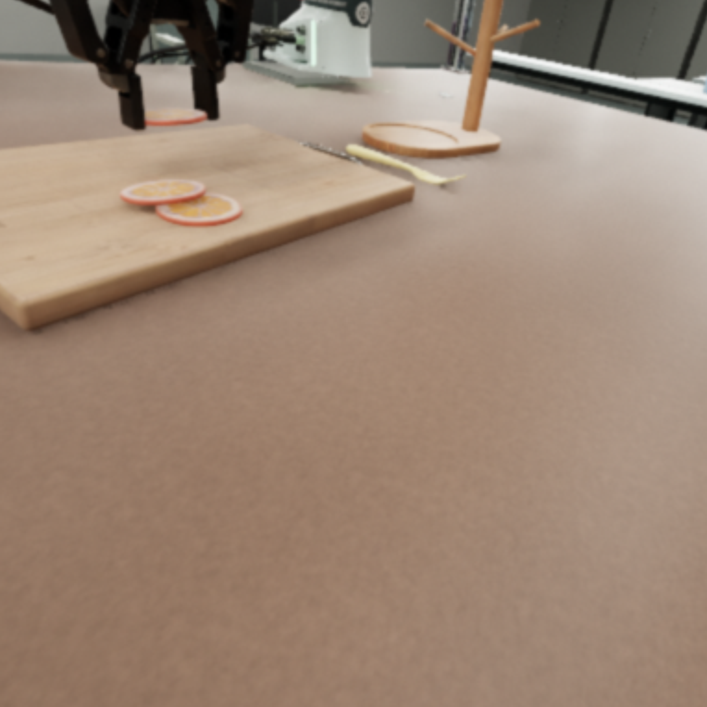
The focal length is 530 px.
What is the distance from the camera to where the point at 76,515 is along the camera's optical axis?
0.662 feet

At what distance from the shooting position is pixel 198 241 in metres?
0.34

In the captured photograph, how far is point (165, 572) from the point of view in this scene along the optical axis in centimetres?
18.7

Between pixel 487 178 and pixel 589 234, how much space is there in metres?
0.16

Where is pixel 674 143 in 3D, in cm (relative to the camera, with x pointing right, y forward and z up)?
(62.0, 90.0, 40.4)

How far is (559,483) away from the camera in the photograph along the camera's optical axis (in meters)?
0.22

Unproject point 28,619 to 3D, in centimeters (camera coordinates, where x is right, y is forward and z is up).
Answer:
(-8.9, 17.5, -7.3)

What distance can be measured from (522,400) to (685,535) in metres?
0.09

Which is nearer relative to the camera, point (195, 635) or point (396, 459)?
point (195, 635)

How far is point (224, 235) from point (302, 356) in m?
0.12

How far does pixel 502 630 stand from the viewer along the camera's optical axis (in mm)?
174

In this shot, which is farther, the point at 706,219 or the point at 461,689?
the point at 706,219

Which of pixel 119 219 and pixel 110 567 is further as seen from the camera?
pixel 119 219

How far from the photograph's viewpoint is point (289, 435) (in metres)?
0.24

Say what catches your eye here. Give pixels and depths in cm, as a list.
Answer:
- orange slice (182, 193): 37.5 cm
- wooden rack (398, 137): 64.8 cm
- wooden cutting board (26, 217): 34.4 cm

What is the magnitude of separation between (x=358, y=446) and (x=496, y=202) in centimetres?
36.7

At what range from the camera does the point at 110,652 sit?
0.17 meters

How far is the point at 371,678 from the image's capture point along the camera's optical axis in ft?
0.54
